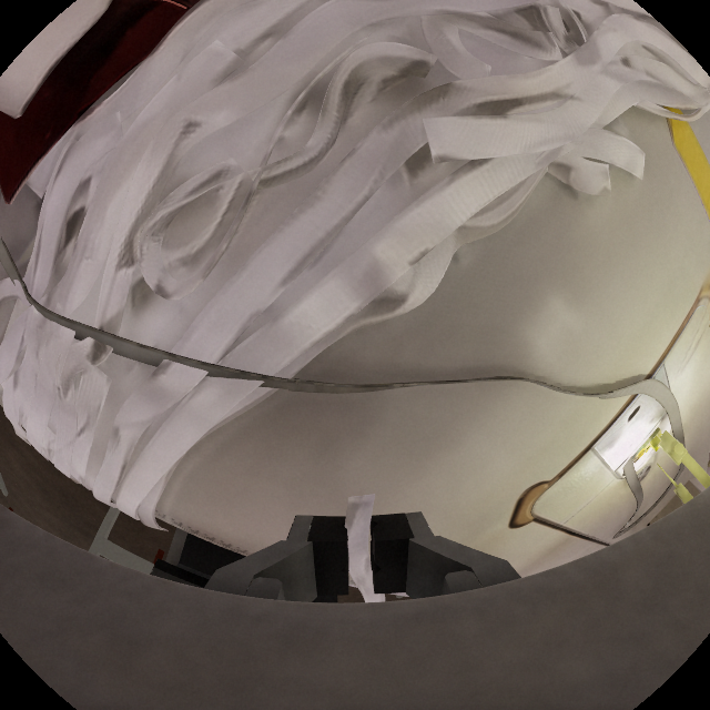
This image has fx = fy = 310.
**The spot at (271,274) is it farther from camera than the spot at (671,372)? True or false?**
False.

**quick q: the spot at (448,229) farther from cam than the grey strip located at (675,419)? True or false?**
False.

**Can you estimate how far the spot at (671,372) is from the spot at (454,163)? Give it in inches. Tell me briefly.**
About 7.2 inches apart.

**Check if the spot at (168,416) is closer to camera than the spot at (537,516). True or false?**
True.

**Taking depth into account, what's the distance between the spot at (537,516) and the grey strip located at (675,419)? Give it in inches. Tell me briefly.**
Looks like 5.1 inches.

**how far the spot at (281,235) from the spot at (168,416)
Give it in inches. Tell me briefly.**
Just about 3.0 inches.

**What's the distance to the spot at (454,163) from the camera position? Give it in inches. Answer in a sentence.**
Its depth is about 2.6 inches.

**distance the spot at (271,274) and the spot at (448,229)
Give it in inches. Answer in a sentence.**
It's about 1.8 inches.

